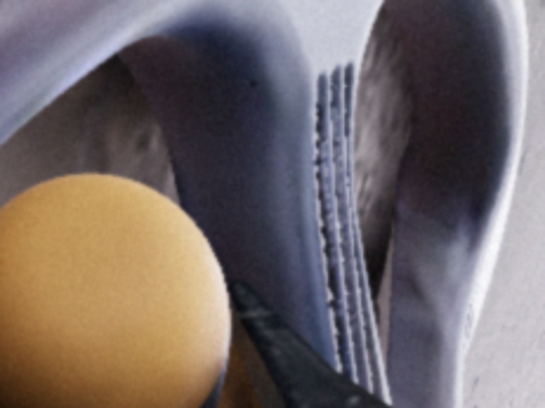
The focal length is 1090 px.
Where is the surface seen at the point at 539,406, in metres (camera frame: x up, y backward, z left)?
(-0.156, -0.913, -0.204)

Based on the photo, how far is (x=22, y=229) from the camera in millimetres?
106

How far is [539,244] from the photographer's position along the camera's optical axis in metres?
0.637

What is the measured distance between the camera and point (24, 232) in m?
0.106

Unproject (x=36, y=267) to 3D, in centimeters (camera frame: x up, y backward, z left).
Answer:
(-0.6, -10.4, 2.3)

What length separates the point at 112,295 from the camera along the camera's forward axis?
0.341 feet

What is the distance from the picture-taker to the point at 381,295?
0.409 metres

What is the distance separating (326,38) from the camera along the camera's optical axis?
201 millimetres

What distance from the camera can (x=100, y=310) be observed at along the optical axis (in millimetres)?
103

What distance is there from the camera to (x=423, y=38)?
32.0cm

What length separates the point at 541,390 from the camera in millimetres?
886
